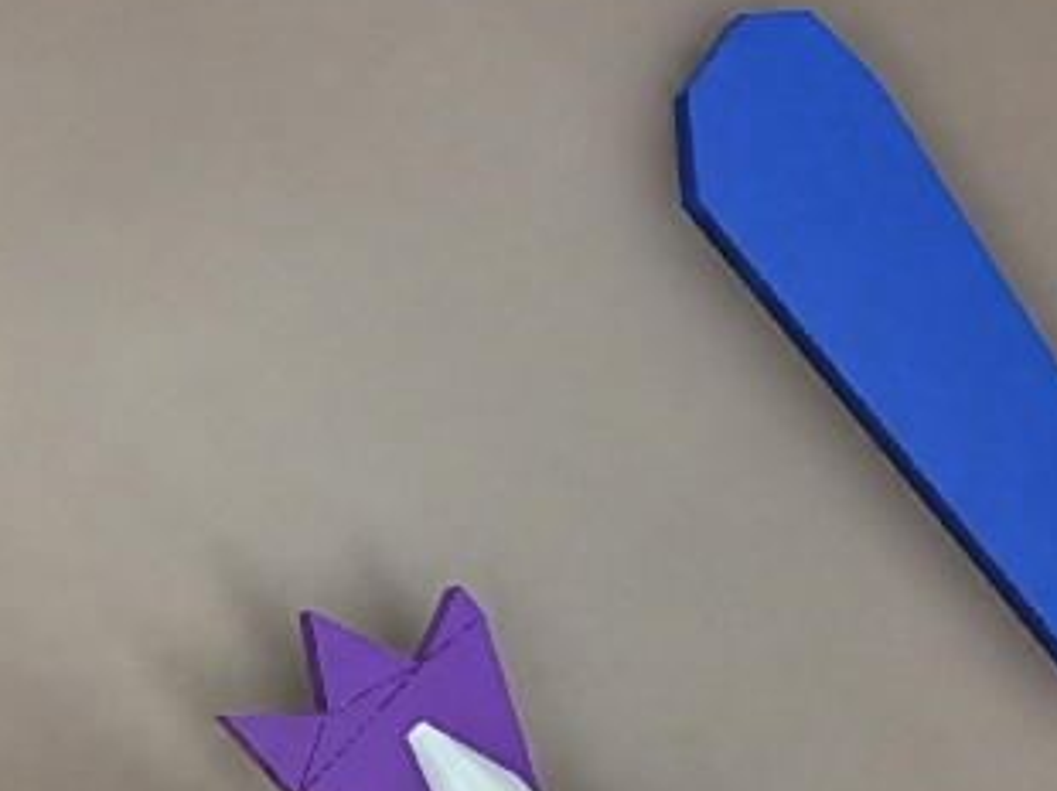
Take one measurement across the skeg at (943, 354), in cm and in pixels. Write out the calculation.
Physical size ≈ 2.9 cm
Opposite edges: (859, 424), (1015, 296)
Size in pixels = √((1015 − 859)² + (424 − 296)²) = 202 px
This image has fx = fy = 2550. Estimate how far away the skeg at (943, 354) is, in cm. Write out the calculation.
Distance = focal length × physical size ÷ size in pixels = 2550 × 2.9 ÷ 202 = 36.6 cm
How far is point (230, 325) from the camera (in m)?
0.346
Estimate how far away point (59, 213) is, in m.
0.340
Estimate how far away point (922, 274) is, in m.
0.358
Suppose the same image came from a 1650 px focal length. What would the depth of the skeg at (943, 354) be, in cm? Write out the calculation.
Distance = focal length × physical size ÷ size in pixels = 1650 × 2.9 ÷ 202 = 23.7 cm
